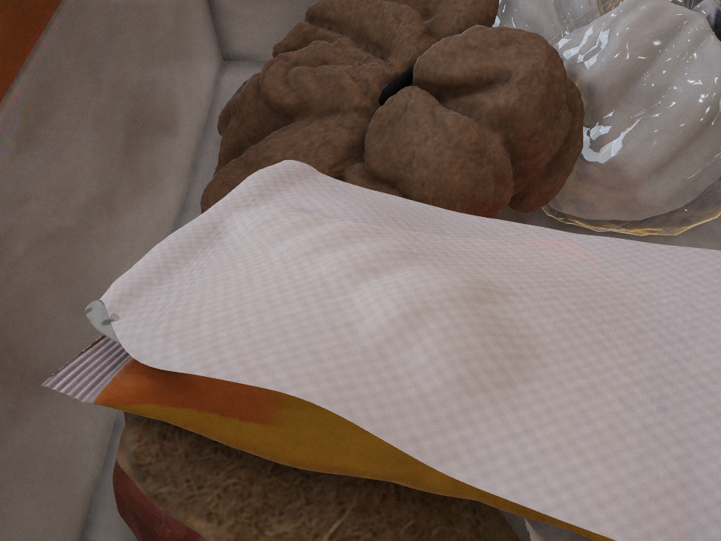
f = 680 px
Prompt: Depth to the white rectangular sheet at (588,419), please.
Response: 10.5 centimeters

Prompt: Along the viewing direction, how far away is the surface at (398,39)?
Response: 20.7 centimeters

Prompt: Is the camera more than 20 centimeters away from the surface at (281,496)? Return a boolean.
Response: false

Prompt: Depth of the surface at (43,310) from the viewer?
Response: 16.7 centimeters

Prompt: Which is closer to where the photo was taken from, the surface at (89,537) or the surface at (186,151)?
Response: the surface at (89,537)

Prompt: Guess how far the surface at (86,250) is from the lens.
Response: 18.7 centimeters

